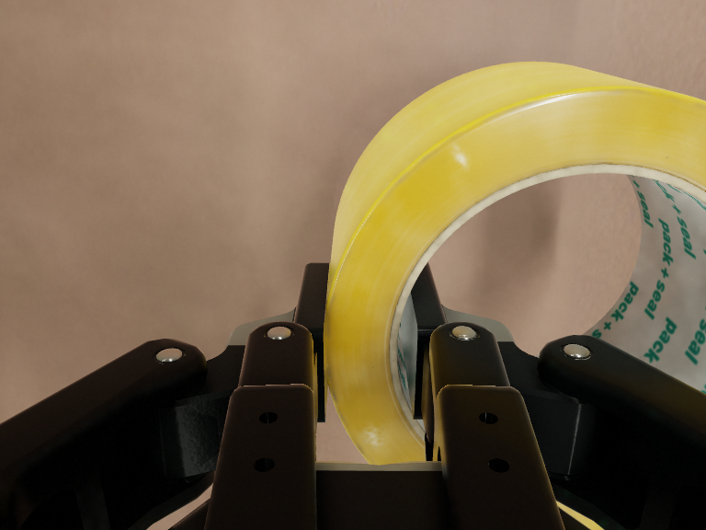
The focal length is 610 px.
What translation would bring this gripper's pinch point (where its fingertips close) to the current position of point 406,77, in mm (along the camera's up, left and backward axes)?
(79, -17, -79)

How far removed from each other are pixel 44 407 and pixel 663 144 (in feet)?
0.374

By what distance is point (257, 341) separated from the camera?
106 mm

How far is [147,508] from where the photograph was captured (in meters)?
0.103

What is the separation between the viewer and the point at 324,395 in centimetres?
12.3

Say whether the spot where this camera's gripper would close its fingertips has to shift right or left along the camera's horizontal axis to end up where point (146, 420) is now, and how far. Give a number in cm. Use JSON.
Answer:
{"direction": "left", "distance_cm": 3.8}

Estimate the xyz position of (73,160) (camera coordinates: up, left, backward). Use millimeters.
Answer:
(42, 113, -249)

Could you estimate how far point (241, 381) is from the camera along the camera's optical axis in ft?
0.315

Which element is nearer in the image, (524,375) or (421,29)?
(524,375)

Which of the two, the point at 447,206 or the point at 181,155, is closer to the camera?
the point at 447,206

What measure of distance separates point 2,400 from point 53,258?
3.30 inches

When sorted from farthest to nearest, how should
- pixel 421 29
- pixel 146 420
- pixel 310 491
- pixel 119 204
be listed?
pixel 119 204 > pixel 421 29 > pixel 146 420 > pixel 310 491

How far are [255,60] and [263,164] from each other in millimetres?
40

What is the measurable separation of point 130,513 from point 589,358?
8.0 centimetres

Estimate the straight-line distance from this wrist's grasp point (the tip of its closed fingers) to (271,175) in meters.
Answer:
0.111

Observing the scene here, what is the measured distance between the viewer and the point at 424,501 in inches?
2.98

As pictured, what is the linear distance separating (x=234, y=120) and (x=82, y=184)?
7.0 cm

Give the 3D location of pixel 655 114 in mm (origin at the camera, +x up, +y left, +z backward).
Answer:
(27, -55, -112)

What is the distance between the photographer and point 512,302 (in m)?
0.271

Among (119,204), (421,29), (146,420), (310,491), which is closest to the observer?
(310,491)

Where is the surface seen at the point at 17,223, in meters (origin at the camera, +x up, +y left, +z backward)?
(0.018, 0.142, -0.260)

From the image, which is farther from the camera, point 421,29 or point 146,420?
point 421,29

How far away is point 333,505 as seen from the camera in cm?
7.5

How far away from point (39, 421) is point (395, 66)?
0.185m

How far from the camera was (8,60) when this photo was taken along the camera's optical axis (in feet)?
0.767

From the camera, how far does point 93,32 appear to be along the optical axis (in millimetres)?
230

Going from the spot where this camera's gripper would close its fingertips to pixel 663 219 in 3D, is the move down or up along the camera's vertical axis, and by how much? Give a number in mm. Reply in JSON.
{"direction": "up", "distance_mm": 20}
